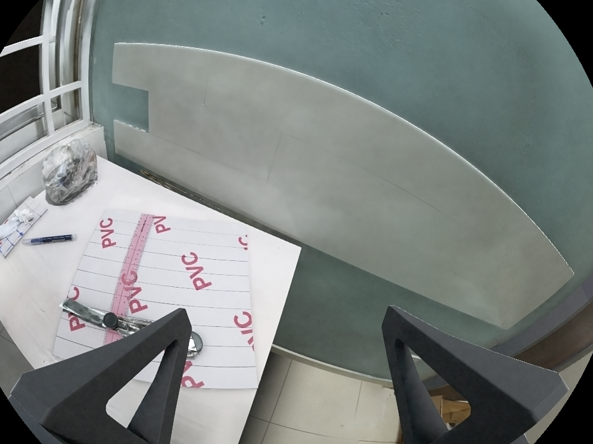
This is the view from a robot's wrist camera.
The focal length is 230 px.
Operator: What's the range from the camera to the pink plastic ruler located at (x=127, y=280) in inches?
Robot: Approx. 11.0 inches
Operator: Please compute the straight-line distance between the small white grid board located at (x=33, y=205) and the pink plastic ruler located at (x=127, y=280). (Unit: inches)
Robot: Approx. 13.5 inches
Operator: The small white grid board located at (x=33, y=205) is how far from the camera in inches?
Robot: Approx. 10.3 inches
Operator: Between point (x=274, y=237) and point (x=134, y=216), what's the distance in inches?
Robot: Approx. 11.3 inches
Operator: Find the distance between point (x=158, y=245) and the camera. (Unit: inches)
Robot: Approx. 13.6 inches
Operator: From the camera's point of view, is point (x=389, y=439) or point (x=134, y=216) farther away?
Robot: Point (x=389, y=439)
